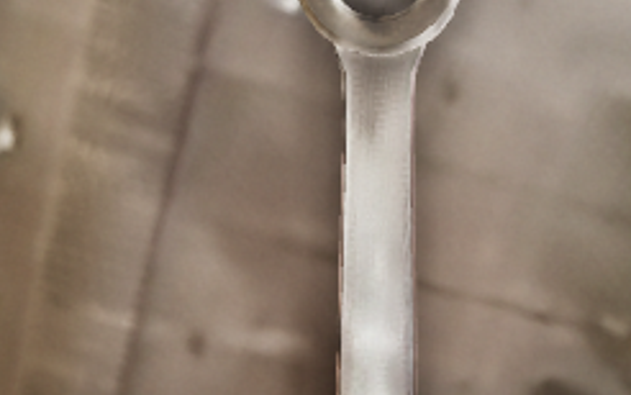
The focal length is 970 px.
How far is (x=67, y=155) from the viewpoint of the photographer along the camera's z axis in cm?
19.5

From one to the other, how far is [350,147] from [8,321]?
77 millimetres

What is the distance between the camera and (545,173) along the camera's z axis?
0.187 meters

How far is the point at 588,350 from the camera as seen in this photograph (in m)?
0.188

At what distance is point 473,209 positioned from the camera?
0.188 meters

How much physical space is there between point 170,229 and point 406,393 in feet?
0.184

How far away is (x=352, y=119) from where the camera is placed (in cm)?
18.3

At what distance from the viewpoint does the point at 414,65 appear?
0.596ft

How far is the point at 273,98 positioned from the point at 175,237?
0.109ft

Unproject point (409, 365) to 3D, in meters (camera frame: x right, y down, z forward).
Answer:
(0.018, 0.032, 0.186)

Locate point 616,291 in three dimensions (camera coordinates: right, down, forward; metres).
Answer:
(0.059, 0.018, 0.187)

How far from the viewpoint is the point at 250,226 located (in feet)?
0.633

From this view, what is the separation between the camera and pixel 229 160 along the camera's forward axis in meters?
0.192

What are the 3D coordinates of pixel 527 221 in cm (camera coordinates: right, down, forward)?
(4.1, 0.5, 18.8)

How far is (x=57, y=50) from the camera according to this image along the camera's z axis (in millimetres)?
194

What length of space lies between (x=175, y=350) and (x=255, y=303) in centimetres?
1.9

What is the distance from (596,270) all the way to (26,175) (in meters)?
0.113
